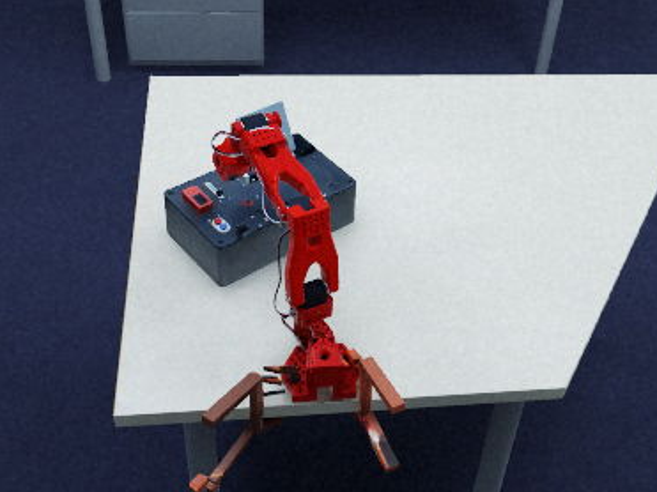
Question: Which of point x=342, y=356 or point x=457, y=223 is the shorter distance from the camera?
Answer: point x=342, y=356

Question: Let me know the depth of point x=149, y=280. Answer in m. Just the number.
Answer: 1.39

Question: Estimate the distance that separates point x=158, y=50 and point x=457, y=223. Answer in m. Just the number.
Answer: 1.78

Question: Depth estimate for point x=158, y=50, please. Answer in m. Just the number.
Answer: 3.01

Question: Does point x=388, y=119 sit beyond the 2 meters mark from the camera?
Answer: no

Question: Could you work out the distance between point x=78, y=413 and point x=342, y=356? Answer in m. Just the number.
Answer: 1.04

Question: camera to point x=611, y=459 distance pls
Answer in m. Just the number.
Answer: 2.04

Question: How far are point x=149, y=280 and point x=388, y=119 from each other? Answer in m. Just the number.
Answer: 0.57

